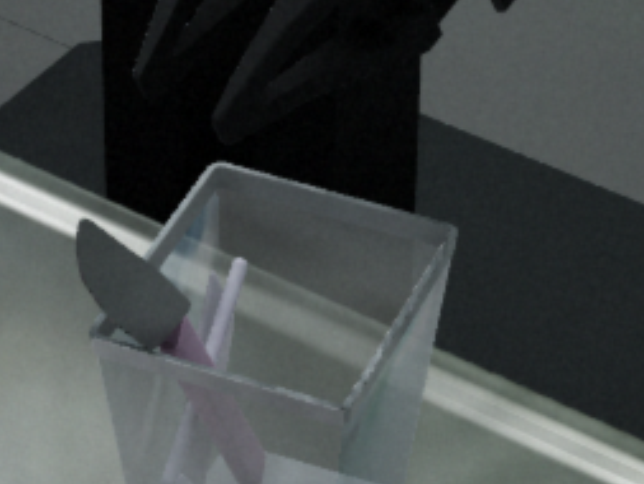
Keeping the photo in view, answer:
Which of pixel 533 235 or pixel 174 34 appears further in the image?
pixel 533 235

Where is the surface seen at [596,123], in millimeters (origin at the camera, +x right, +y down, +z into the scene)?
(201, -87, 2732)

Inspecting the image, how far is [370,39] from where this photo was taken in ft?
3.711

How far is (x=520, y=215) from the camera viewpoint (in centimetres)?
224.3

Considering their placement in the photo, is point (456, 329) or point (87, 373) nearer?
point (87, 373)

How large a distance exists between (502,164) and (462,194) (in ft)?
0.131

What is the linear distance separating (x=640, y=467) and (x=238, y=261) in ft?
0.523

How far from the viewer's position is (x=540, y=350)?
7.043ft

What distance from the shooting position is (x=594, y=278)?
2.197 m

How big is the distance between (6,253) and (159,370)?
0.226m

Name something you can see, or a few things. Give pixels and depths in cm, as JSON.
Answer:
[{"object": "slender pale rod", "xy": [225, 304], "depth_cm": 120.6}, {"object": "paring knife", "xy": [141, 301], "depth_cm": 112.7}]

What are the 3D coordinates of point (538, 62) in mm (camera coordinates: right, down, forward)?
(161, -134, 2789)

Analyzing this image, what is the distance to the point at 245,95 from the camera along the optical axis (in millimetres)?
1100

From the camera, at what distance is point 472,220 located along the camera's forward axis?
2238mm

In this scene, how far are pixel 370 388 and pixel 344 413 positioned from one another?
19 millimetres

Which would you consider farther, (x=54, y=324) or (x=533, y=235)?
(x=533, y=235)

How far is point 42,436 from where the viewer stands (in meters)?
1.270

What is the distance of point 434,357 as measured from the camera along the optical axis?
1301mm
